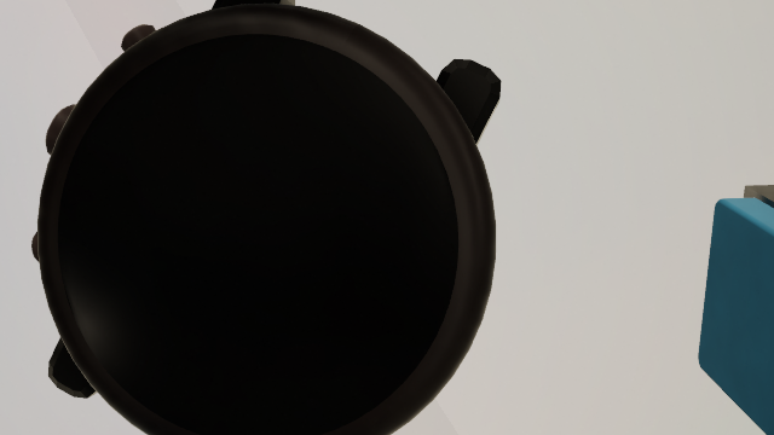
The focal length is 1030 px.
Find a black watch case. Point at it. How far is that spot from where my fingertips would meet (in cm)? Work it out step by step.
Where the fingertips would meet: pixel (270, 291), depth ~ 9.0 cm
Black watch case: pixel (302, 323), depth ~ 9.5 cm
Forward = object depth - fingertip depth = 9.5 - 9.0 = 0.5 cm
Right of the fingertips ~ 0.3 cm
Down from the fingertips ~ 0.3 cm
Distance = sqrt(forward**2 + right**2 + down**2) = sqrt(0.5**2 + 0.3**2 + 0.3**2) = 0.7 cm
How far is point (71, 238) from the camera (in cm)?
10.0
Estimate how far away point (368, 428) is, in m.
0.095
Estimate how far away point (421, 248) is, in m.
0.093
